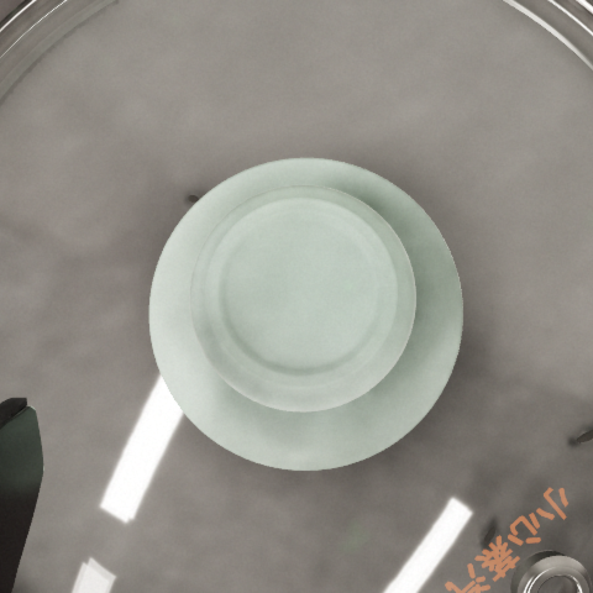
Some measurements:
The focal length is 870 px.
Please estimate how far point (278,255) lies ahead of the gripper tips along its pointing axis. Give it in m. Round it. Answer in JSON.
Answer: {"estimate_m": 0.02}
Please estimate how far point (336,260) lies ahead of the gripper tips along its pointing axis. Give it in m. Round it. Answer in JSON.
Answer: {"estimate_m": 0.02}
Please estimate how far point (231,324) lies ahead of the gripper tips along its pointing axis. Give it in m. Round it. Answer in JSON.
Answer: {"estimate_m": 0.02}
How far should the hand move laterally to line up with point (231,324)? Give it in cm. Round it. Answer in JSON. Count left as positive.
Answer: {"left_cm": 1}
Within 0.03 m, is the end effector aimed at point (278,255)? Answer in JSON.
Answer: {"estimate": true}
